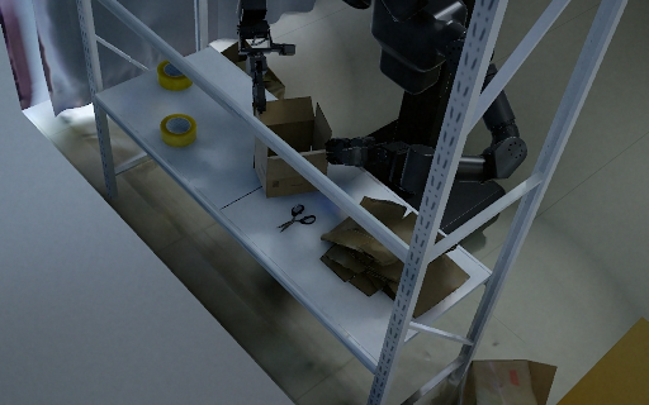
| farther target (the point at (288, 133), the point at (617, 394)) | The point at (288, 133). |
| 3D distance between the flattened cardboard box at (337, 253) and the yellow tape roll at (175, 123) | 0.76 m. |
| the yellow tape roll at (175, 123)-the point at (345, 261) closer to camera | The point at (345, 261). |
